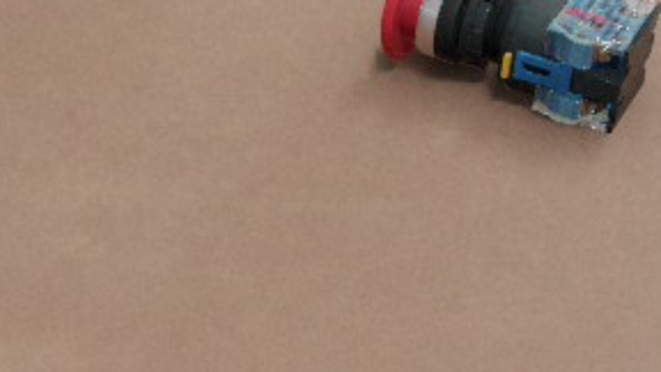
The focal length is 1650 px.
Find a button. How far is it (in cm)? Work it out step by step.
Pixel: (568, 40)
Edges: (385, 4), (644, 69)
Size in pixels = √((644 - 385)² + (69 - 4)²) = 267 px
Physical size ≈ 8.1 cm
Depth = focal length × physical size / size in pixels = 1650 × 8.1 / 267 = 50.1 cm
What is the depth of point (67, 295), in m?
0.445
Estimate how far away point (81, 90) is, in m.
0.530
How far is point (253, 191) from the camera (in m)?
0.481
